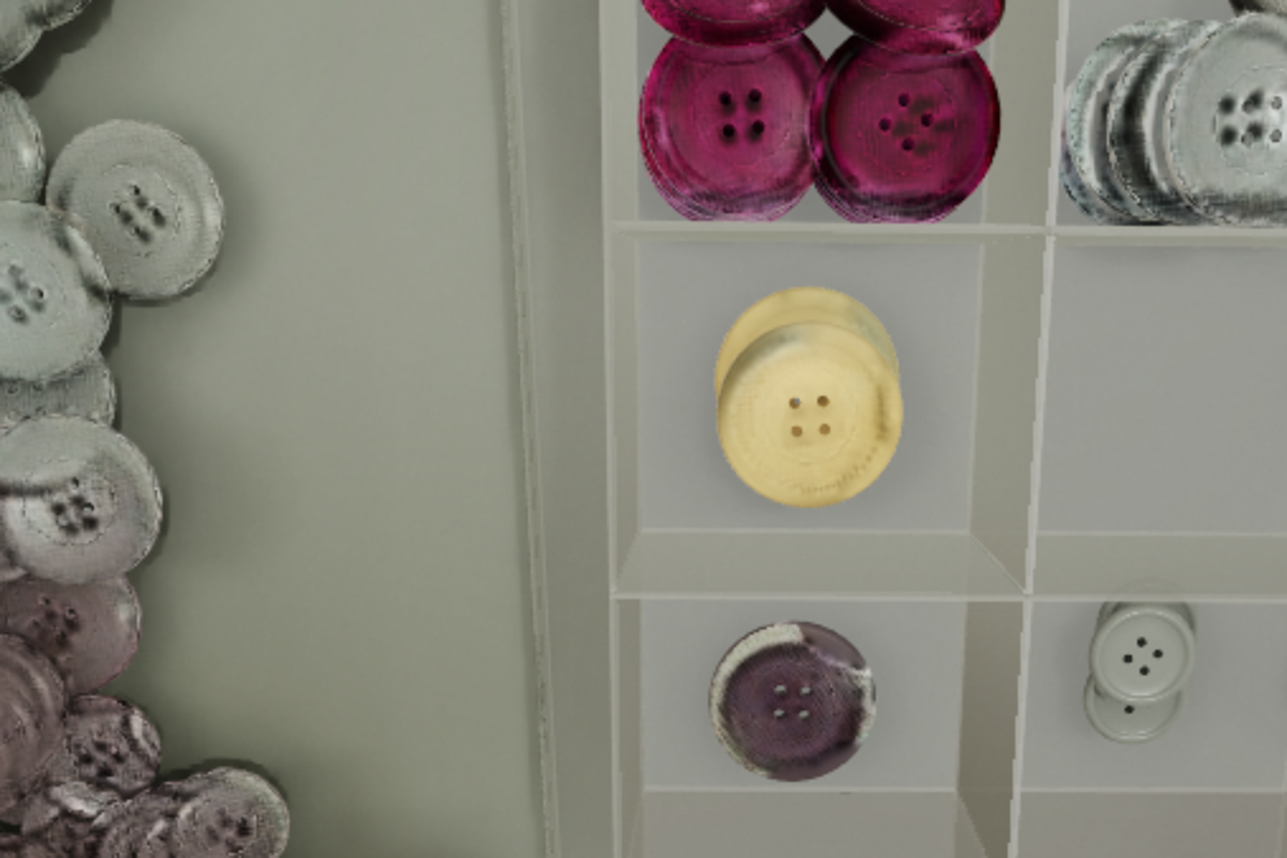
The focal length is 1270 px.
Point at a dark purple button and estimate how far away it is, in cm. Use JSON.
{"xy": [734, 699], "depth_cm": 21.7}
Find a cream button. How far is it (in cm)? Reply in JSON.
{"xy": [775, 371], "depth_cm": 20.1}
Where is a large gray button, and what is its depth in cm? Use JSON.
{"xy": [110, 173], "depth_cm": 19.6}
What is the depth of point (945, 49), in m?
0.178
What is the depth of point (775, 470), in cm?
20.5
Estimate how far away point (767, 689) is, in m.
0.217
